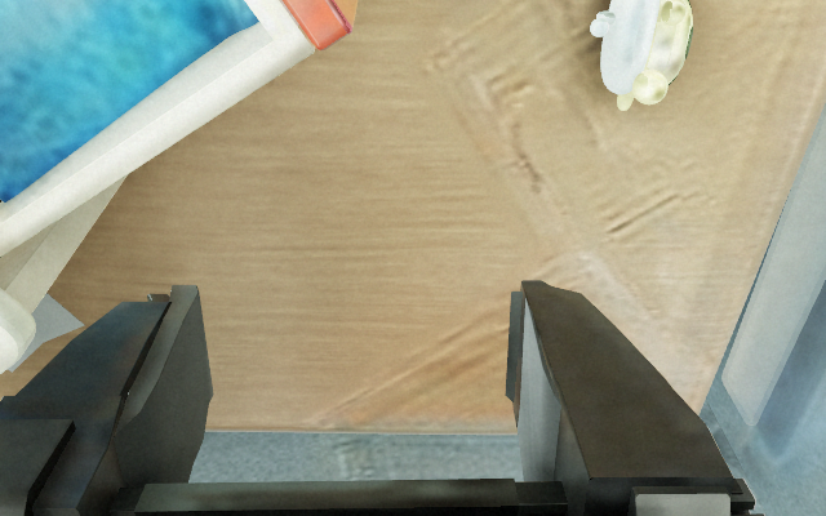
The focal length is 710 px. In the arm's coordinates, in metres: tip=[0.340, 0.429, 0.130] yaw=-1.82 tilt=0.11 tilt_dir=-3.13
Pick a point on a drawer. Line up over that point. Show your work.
Drawer: pixel (56, 199)
Where the gripper would land: (372, 79)
Gap right in the image ≈ -0.070 m
Gap up in the image ≈ 0.002 m
Image right, in the arm's axes = (cos(yaw), sin(yaw)) = (cos(-1.82), sin(-1.82)) = (-0.247, -0.969)
Image up, in the arm's axes = (-sin(yaw), cos(yaw)) = (0.969, -0.247)
Move = gap right × image right + gap up × image up = -0.070 × (-0.247, -0.969) + 0.002 × (0.969, -0.247) = (0.019, 0.067) m
Target = tip + move = (0.340, 0.429) + (0.019, 0.067) = (0.359, 0.496) m
Length of the move = √(0.019² + 0.067²) = 0.070 m
Lined up before the move (within 0.02 m)? 0.070 ≥ 0.02, so no
